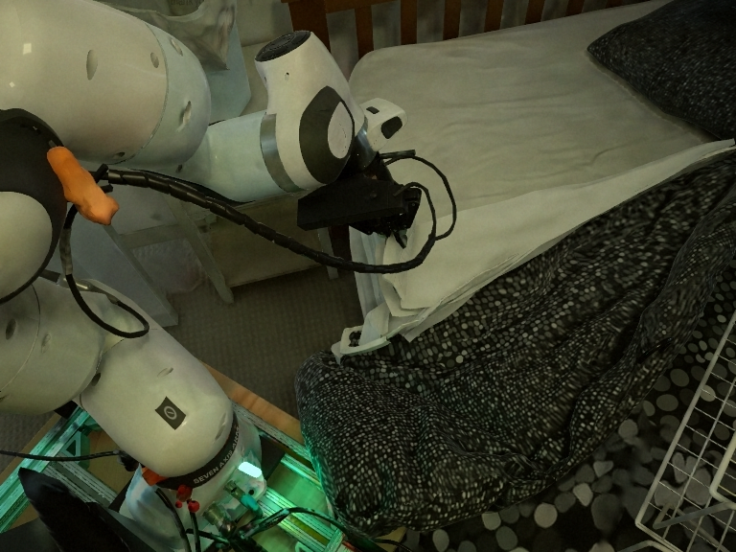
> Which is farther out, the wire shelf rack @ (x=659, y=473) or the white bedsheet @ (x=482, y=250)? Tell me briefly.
The white bedsheet, I'd say.
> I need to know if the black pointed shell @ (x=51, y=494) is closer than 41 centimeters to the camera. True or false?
false
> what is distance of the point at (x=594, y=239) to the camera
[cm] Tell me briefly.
Maybe 105.2 centimeters.
